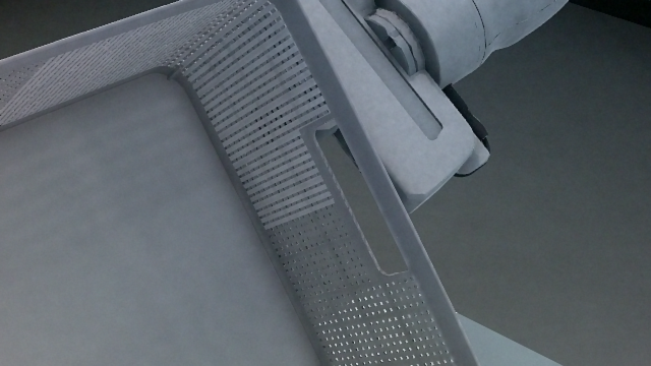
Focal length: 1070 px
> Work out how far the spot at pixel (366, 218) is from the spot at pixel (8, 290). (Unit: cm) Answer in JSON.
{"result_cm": 204.7}
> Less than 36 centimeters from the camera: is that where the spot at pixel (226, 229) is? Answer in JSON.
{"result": false}
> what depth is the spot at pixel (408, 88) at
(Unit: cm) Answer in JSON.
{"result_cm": 72.9}
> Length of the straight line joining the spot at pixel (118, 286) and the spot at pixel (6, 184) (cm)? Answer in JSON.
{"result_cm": 9.1}
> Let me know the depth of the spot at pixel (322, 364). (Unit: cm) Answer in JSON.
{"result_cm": 73.9}
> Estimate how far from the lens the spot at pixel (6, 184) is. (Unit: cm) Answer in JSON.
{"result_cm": 62.0}
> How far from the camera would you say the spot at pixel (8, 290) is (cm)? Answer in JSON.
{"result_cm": 60.4}
